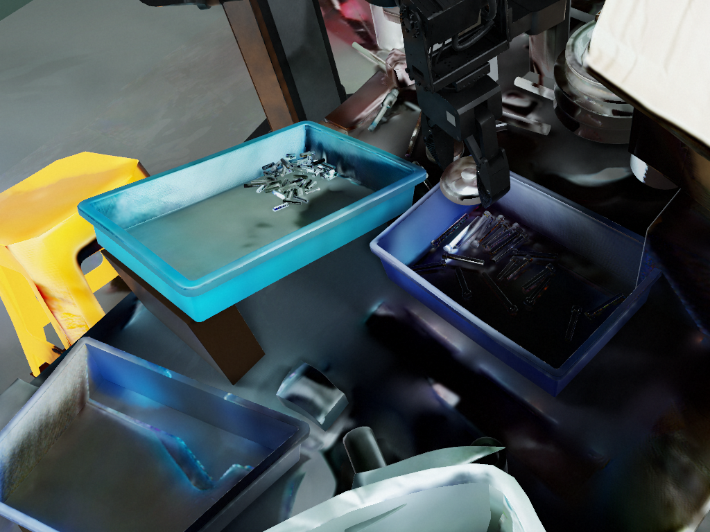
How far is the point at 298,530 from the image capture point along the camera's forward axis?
519 millimetres

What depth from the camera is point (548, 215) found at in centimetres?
82.8

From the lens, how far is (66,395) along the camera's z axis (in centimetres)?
76.0

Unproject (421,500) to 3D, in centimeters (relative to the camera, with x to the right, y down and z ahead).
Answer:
(5.5, 19.4, 55.1)

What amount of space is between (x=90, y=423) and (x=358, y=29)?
6.091ft

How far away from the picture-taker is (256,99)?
7.160 feet

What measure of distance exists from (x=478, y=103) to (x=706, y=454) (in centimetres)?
41.7

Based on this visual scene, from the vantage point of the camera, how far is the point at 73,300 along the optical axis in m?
1.181

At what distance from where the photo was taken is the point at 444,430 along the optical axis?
0.732 metres

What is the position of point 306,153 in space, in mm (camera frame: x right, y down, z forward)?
(-72, -167, 988)

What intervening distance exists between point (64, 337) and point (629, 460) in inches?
38.62

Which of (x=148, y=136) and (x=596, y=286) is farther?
(x=148, y=136)

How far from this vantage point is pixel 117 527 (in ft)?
2.300

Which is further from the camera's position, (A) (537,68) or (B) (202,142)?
(B) (202,142)

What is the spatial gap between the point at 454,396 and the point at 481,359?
56mm

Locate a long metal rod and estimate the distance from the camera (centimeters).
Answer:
(543, 127), 96.5 centimeters

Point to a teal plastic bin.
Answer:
[177, 234]

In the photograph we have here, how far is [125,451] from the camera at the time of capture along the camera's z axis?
2.494 feet

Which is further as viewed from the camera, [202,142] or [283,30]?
[202,142]

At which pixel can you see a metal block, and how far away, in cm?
[311, 383], 77.0 cm
